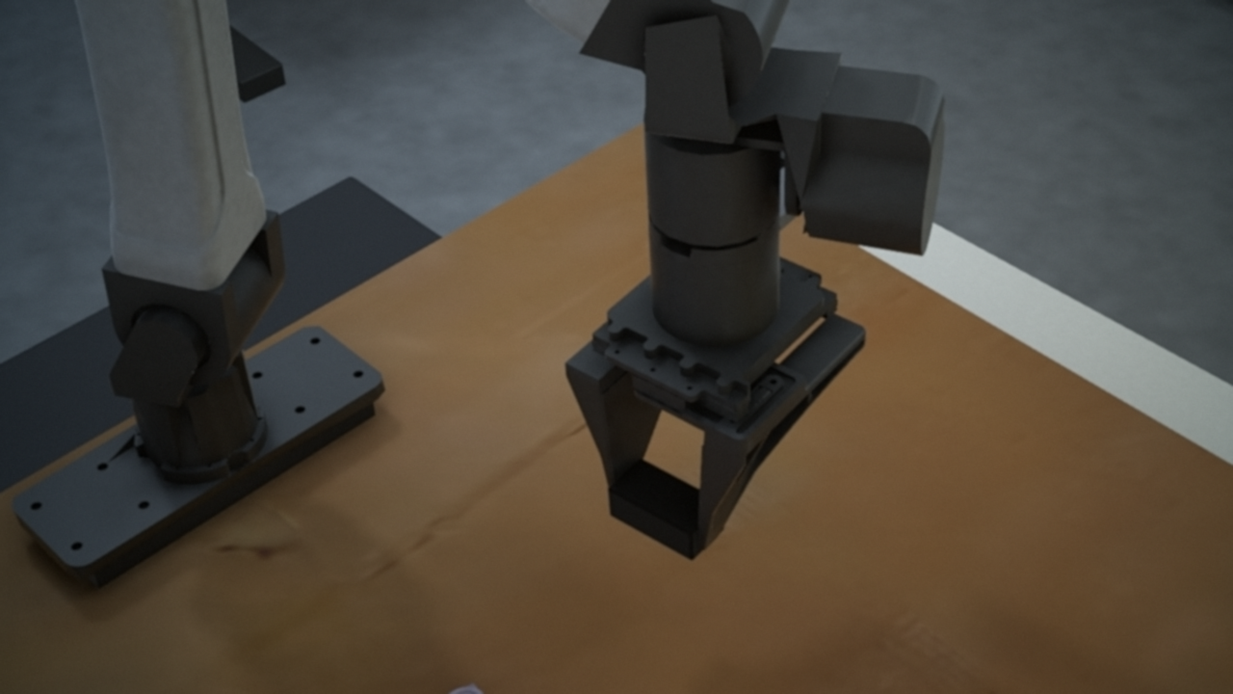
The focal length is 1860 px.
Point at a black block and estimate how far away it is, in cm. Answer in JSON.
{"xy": [646, 497], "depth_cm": 86.5}
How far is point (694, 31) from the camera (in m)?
0.699
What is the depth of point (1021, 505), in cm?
97.3
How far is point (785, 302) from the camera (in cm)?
83.3
